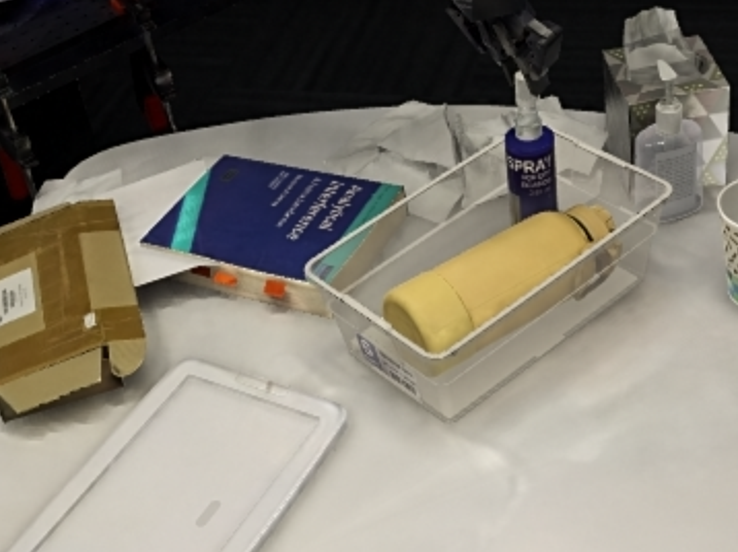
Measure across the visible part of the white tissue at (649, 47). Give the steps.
Physical size ~ 6.5 cm
Edge pixels: (625, 54), (684, 38)
Apparent size = sqrt((684 - 625)**2 + (54 - 38)**2) = 61 px
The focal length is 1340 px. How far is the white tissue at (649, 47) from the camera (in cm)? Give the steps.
Distance from the camera = focal length * physical size / apparent size = 1340 * 6.5 / 61 = 142.8 cm
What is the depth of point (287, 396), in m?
1.306
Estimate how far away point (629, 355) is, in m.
1.304
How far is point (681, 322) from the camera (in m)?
1.331
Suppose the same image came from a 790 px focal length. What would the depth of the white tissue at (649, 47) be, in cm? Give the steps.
Distance from the camera = focal length * physical size / apparent size = 790 * 6.5 / 61 = 84.2 cm
